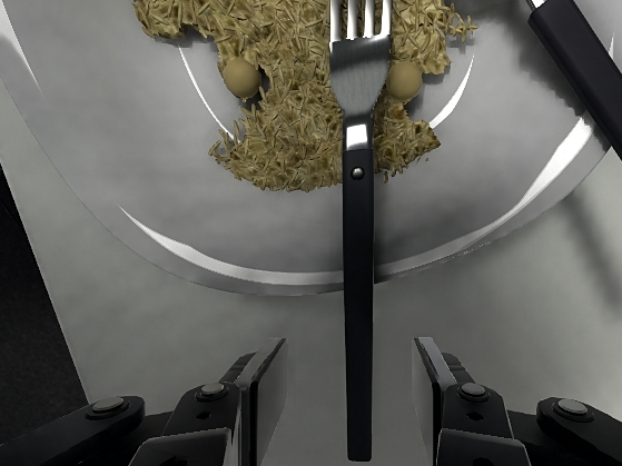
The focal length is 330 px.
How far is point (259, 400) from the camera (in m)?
0.08
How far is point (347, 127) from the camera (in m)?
0.12
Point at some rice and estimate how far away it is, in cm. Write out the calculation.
Location: (258, 144)
Edge pixels: (238, 179), (271, 104)
Span in the image = √((271 - 238)² + (179 - 104)²) = 82 px
Real span ≈ 3.4 cm
Distance = focal length × real span / span in the image = 330 × 3.4 / 82 = 13.7 cm
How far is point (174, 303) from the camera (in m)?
0.17
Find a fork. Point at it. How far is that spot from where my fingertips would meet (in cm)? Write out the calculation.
Where the fingertips would meet: pixel (349, 363), depth ≈ 11.8 cm
Fork: pixel (357, 89), depth ≈ 12.1 cm
Forward = object depth - fingertip depth = 12.1 - 11.8 = 0.3 cm
Right of the fingertips ≈ 0.3 cm
Down from the fingertips ≈ -9.8 cm
Straight-line distance = √(forward² + right² + down²) = √(0.3² + 0.3² + (-9.8)²) = 9.8 cm
